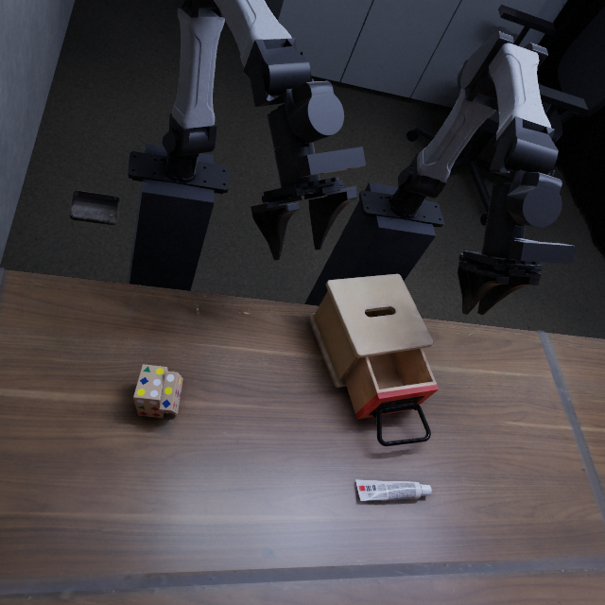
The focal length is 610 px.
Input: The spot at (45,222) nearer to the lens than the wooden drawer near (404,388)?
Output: No
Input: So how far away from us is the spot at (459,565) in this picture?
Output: 930 mm
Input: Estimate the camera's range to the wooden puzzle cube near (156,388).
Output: 880 mm
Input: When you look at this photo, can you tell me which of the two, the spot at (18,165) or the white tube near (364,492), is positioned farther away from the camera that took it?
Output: The spot at (18,165)
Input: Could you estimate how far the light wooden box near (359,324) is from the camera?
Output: 999 mm
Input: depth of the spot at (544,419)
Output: 1150 mm
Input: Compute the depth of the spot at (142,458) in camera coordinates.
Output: 879 mm
